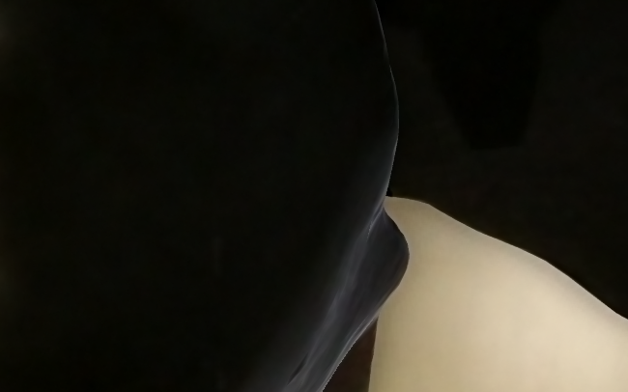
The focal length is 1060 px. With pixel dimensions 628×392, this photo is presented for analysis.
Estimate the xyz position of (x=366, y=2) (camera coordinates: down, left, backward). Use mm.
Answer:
(-21, -6, -115)

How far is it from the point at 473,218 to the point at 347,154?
5.4cm

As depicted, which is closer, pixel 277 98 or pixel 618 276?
pixel 277 98

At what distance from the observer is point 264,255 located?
11.0 cm

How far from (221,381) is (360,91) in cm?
3.6

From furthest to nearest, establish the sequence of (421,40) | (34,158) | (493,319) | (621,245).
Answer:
(493,319), (621,245), (421,40), (34,158)

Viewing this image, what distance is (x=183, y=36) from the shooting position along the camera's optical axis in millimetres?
101

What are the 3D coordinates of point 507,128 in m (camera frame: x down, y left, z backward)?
(-0.010, -0.028, -0.155)

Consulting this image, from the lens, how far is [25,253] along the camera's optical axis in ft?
0.327

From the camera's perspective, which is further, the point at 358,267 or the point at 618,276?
the point at 618,276

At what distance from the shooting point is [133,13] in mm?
101

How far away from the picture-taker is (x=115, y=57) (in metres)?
0.101

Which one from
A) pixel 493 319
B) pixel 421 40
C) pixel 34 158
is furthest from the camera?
pixel 493 319

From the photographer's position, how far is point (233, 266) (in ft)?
0.349

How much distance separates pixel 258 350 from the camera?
11.5 centimetres

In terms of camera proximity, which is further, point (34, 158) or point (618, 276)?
point (618, 276)

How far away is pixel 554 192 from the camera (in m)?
0.163

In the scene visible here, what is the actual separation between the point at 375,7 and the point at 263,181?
0.97 inches

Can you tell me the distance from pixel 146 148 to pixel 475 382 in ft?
0.387

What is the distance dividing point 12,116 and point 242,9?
0.94 inches

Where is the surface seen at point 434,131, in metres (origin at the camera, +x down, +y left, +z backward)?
(-0.009, -0.017, -0.154)

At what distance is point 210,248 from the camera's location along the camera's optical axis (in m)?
0.104
